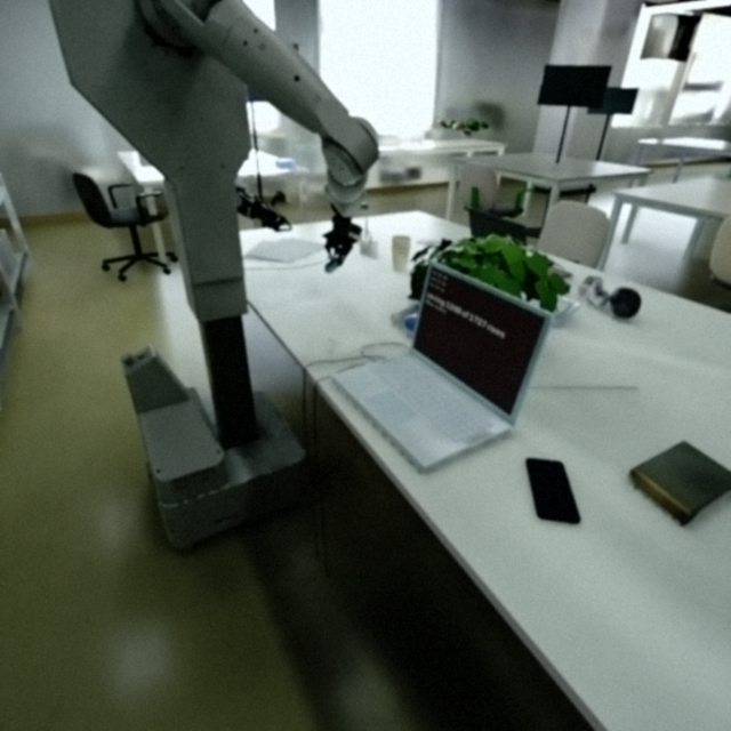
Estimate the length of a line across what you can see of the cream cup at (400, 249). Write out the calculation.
Physical size: about 14.8 cm
Endpoints: (400, 235), (400, 272)
Size in the image = 272 - 235 = 37 px
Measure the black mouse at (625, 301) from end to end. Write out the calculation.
Physical size: about 10.0 cm
Endpoints: (625, 286), (625, 318)
Size in the image = 318 - 286 = 32 px
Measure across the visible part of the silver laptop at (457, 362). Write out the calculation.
Physical size: about 38.2 cm
Endpoints: (390, 440), (513, 297)
Size in the image = sqrt((513 - 390)^2 + (440 - 297)^2) = 189 px
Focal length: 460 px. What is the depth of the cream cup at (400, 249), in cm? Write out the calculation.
Depth = focal length * physical size / size in the image = 460 * 14.8 / 37 = 184.0 cm
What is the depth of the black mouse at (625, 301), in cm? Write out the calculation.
Depth = focal length * physical size / size in the image = 460 * 10.0 / 32 = 143.8 cm
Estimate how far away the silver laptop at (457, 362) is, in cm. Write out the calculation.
Depth = focal length * physical size / size in the image = 460 * 38.2 / 189 = 93.0 cm
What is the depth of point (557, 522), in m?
0.774
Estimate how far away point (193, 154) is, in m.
1.157
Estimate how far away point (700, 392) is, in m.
1.123
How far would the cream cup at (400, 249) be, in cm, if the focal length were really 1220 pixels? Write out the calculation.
Depth = focal length * physical size / size in the image = 1220 * 14.8 / 37 = 488.0 cm
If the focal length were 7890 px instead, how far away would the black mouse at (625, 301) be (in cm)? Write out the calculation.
Depth = focal length * physical size / size in the image = 7890 * 10.0 / 32 = 2465.6 cm
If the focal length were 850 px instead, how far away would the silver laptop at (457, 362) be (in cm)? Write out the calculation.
Depth = focal length * physical size / size in the image = 850 * 38.2 / 189 = 171.8 cm
